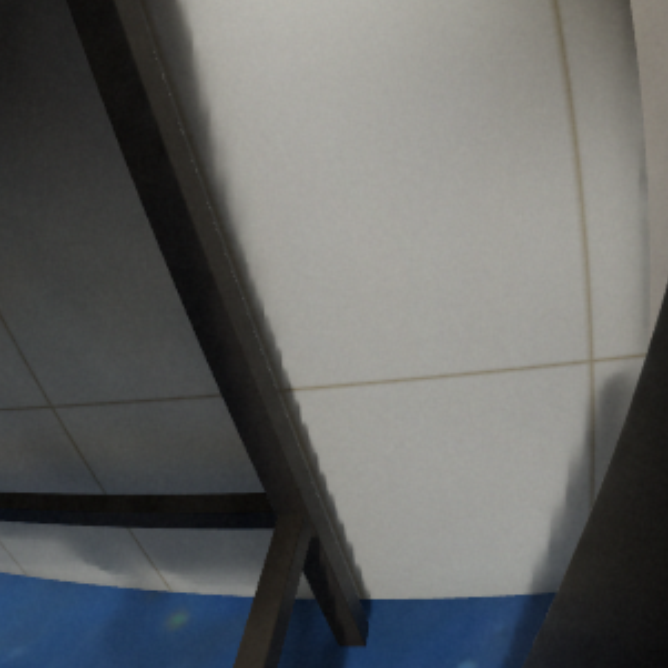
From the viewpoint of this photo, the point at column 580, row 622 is 8 inches away.
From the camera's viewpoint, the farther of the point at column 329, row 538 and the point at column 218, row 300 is the point at column 329, row 538.
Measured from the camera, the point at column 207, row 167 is 18 inches away.
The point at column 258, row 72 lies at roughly 16 inches from the camera.
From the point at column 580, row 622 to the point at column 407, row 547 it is 18 inches.
